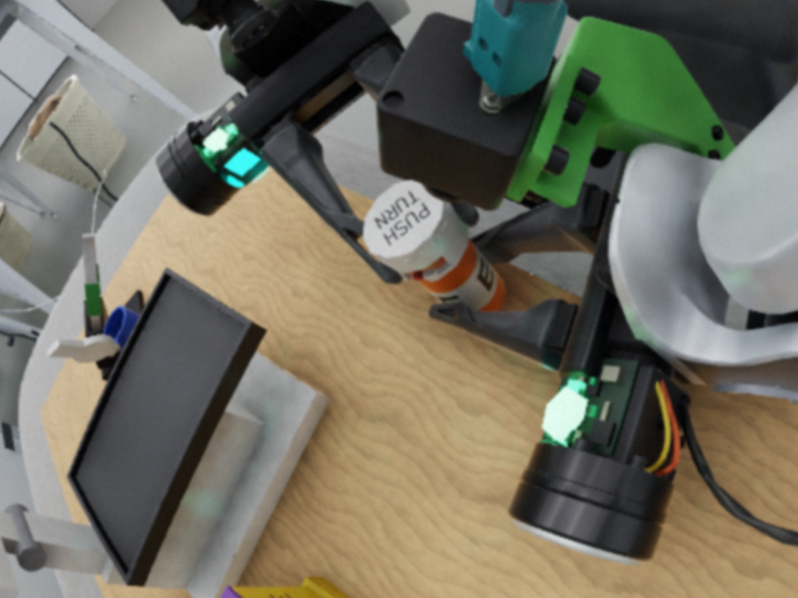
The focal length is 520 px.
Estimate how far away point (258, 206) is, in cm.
34.1
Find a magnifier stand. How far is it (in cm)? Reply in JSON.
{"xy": [151, 452], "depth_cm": 18.9}
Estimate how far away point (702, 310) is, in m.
0.12
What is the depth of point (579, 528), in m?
0.11
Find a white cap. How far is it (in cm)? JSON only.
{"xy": [403, 217], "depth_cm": 17.9}
